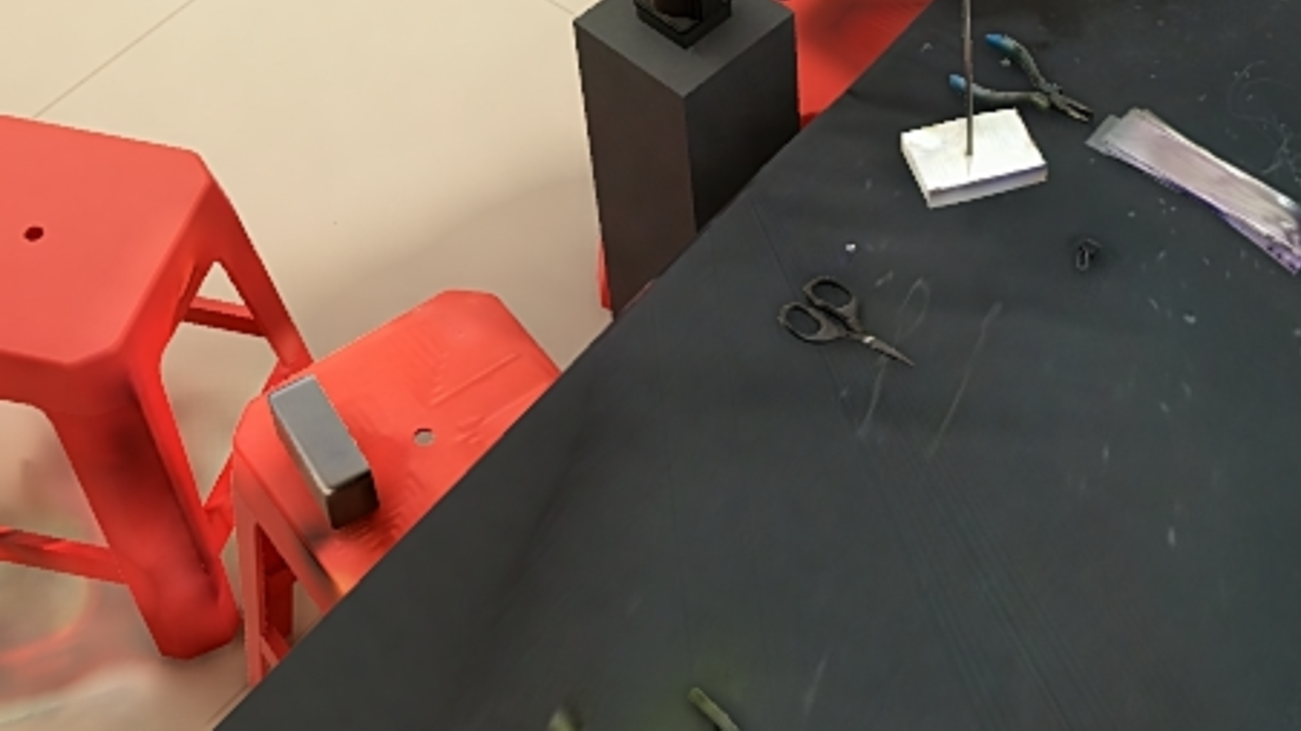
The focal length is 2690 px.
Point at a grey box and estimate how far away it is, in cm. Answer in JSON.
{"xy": [335, 484], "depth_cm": 233.9}
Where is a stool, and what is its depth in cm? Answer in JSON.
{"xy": [142, 243], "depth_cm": 260.5}
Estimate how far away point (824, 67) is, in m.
2.775
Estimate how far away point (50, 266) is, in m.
2.584
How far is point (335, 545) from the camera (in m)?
2.368
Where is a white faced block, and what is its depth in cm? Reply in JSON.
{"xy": [928, 153], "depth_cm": 221.1}
